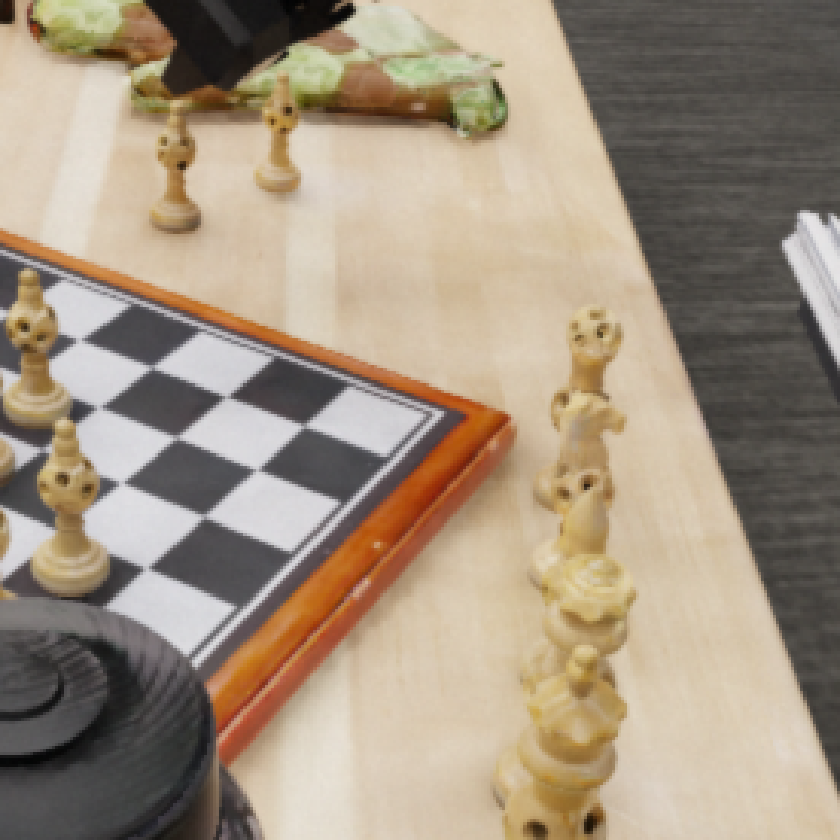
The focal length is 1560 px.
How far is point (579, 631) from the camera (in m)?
0.487
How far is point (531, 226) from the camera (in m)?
0.906
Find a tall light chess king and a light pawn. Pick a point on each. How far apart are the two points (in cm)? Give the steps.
Tall light chess king: at (561, 765), depth ≈ 43.3 cm
Light pawn: at (38, 394), depth ≈ 65.1 cm
Gap in the image plane ≈ 23.1 cm
Depth gap = 65.1 - 43.3 = 21.8 cm
Straight-line distance = √(gap in the image plane² + depth gap²) = √(23.1² + 21.8²) = 31.8 cm
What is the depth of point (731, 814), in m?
0.549
